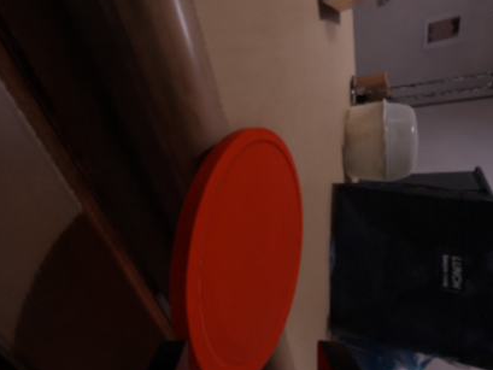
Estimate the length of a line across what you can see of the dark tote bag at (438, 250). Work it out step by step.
Real size ≈ 24.7 cm
Opposite edges: (420, 353), (450, 189)
Size in the image = √((450 - 420)² + (353 - 189)²) = 167 px
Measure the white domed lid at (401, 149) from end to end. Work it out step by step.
Real size ≈ 16.5 cm
Opposite edges: (401, 105), (401, 178)
Size in the image = 178 - 105 = 73 px
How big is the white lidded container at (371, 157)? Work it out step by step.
Real size ≈ 17.9 cm
Opposite edges: (364, 105), (364, 179)
Size in the image = 179 - 105 = 74 px
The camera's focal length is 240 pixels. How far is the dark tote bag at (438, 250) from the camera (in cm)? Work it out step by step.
Distance from the camera = focal length · real size / size in the image = 240 · 24.7 / 167 = 35.5 cm
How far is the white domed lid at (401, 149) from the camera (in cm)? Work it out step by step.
Distance from the camera = focal length · real size / size in the image = 240 · 16.5 / 73 = 54.2 cm
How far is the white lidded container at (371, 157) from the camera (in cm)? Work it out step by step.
Distance from the camera = focal length · real size / size in the image = 240 · 17.9 / 74 = 58.1 cm
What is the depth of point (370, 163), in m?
0.540
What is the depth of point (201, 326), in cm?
10.1
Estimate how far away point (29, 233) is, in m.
0.122
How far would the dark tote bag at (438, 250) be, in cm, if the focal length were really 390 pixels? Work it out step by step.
Distance from the camera = focal length · real size / size in the image = 390 · 24.7 / 167 = 57.7 cm
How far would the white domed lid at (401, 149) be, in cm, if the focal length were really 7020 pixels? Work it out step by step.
Distance from the camera = focal length · real size / size in the image = 7020 · 16.5 / 73 = 1586.7 cm
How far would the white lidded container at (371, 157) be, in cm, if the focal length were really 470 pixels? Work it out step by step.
Distance from the camera = focal length · real size / size in the image = 470 · 17.9 / 74 = 113.7 cm
